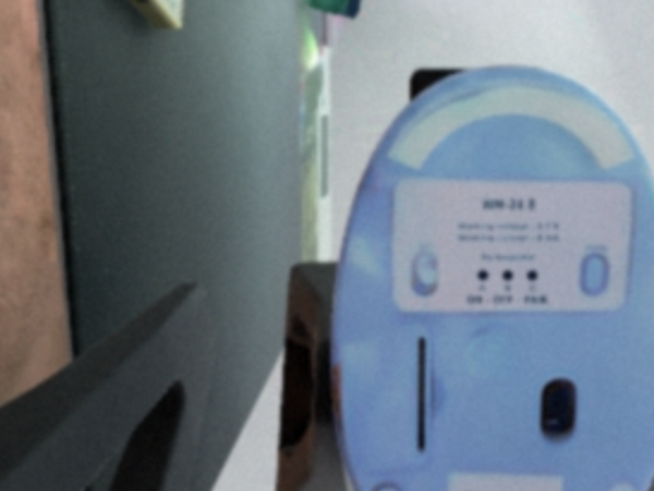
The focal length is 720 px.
Tell me which of the spot at pixel (118, 147) and the spot at pixel (449, 259) is more distant from the lens.
A: the spot at pixel (118, 147)
B: the spot at pixel (449, 259)
A
I need to know which is nearer the camera, the light blue mouse at (537, 360) or the spot at pixel (87, 377).
A: the light blue mouse at (537, 360)
B: the spot at pixel (87, 377)
B
Camera distance of the spot at pixel (631, 161)?
A: 0.4 inches
B: 1.0 inches
C: 4.4 inches
D: 2.1 inches
C
